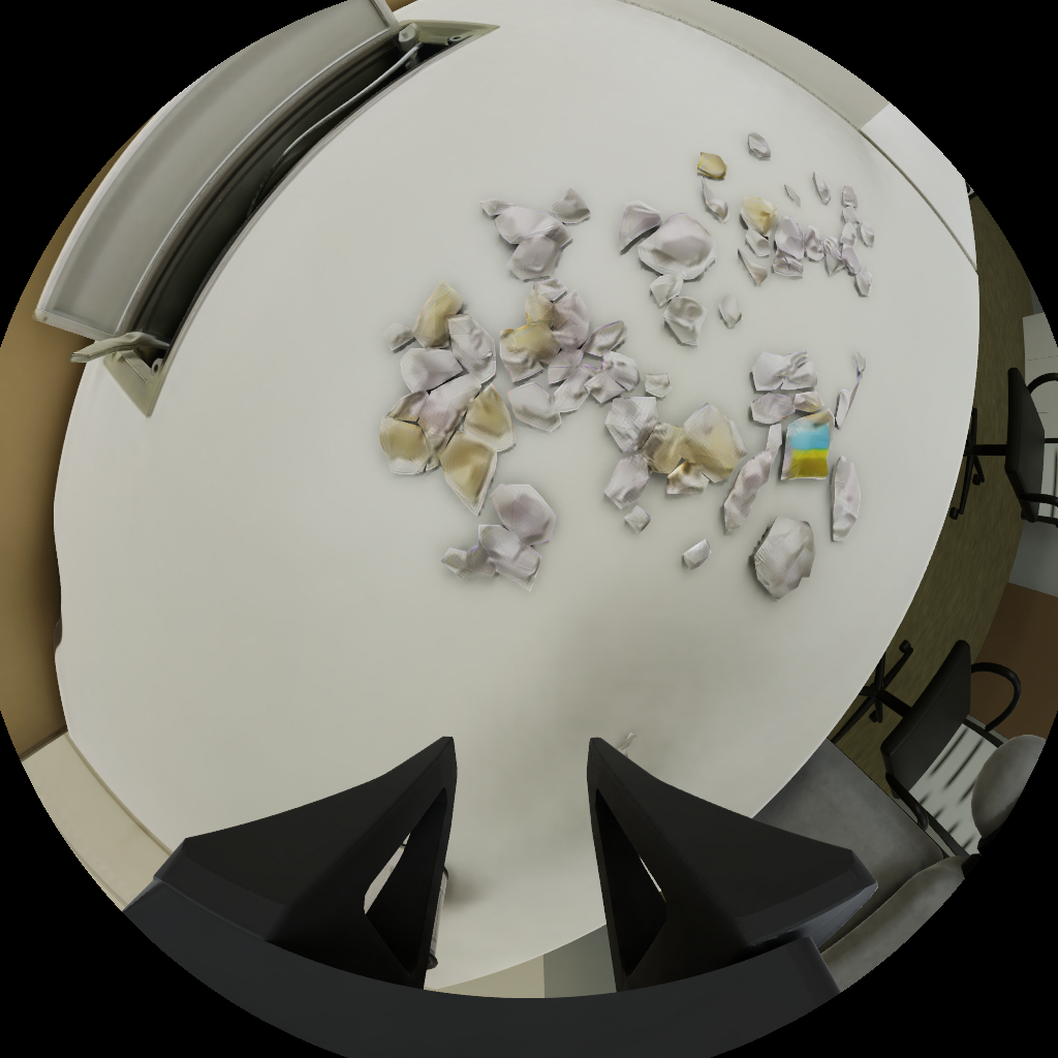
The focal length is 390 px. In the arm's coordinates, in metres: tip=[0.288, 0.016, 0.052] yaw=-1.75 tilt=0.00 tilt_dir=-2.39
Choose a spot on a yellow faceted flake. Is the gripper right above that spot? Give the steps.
Yellow faceted flake: at (406, 454)
Going straight down, the gripper lands at: (524, 612)
Gap right in the image ≈ -0.063 m
Gap up in the image ≈ 0.087 m
Image right, in the arm's axes = (cos(yaw), sin(yaw)) = (cos(-1.75), sin(-1.75)) = (-0.178, -0.984)
Image up, in the arm's axes = (-sin(yaw), cos(yaw)) = (0.984, -0.178)
Move = gap right * image right + gap up * image up = -0.063 * (-0.178, -0.984) + 0.087 * (0.984, -0.178) = (0.097, 0.047) m
Target = tip + move = (0.288, 0.016) + (0.097, 0.047) = (0.385, 0.063) m
Length of the move = sqrt(0.097^2 + 0.047^2) = 0.108 m
Lined up (within 0.02 m)? 0.108 >= 0.02, so no
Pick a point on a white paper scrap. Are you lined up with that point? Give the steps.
White paper scrap: at (636, 217)
Going straight down, the gripper lands at: (524, 612)
Gap right in the image ≈ 0.065 m
Gap up in the image ≈ 0.232 m
Image right, in the arm's axes = (cos(yaw), sin(yaw)) = (cos(-1.75), sin(-1.75)) = (-0.178, -0.984)
Image up, in the arm's axes = (-sin(yaw), cos(yaw)) = (0.984, -0.178)
Move = gap right * image right + gap up * image up = 0.065 * (-0.178, -0.984) + 0.232 * (0.984, -0.178) = (0.217, -0.105) m
Target = tip + move = (0.288, 0.016) + (0.217, -0.105) = (0.505, -0.089) m
Length of the move = sqrt(0.217^2 + (-0.105)^2) = 0.241 m
Lined up (within 0.02 m)? 0.241 >= 0.02, so no
